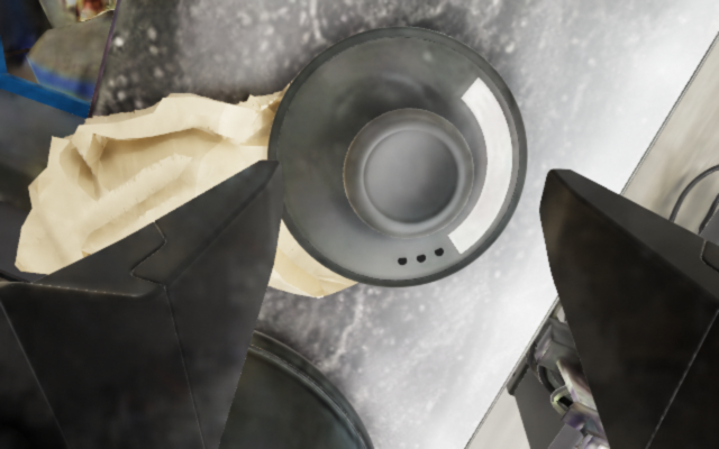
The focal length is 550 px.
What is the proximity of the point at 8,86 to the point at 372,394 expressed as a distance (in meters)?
0.413

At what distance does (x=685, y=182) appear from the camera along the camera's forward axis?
3.363 feet

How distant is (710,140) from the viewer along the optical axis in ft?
3.277

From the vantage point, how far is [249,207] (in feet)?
0.289

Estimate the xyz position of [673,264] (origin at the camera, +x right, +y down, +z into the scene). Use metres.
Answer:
(0.040, 0.005, 0.070)

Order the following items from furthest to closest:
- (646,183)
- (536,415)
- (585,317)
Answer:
(646,183)
(536,415)
(585,317)

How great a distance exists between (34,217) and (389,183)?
0.362ft

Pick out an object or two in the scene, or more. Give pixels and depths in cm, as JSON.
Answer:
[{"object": "black lid", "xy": [426, 163], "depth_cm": 13.9}]

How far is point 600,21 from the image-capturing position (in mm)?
170

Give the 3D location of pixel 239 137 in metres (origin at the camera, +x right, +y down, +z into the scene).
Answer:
(-0.037, -0.027, 0.171)

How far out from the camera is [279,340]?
0.214 metres

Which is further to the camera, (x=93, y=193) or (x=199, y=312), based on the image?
(x=93, y=193)

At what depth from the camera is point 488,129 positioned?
6.42 inches

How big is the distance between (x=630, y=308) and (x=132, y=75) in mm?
171

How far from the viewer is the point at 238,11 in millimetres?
178

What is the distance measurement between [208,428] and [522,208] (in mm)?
140

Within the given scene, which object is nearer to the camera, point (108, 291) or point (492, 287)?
point (108, 291)

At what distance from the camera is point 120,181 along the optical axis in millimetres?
158
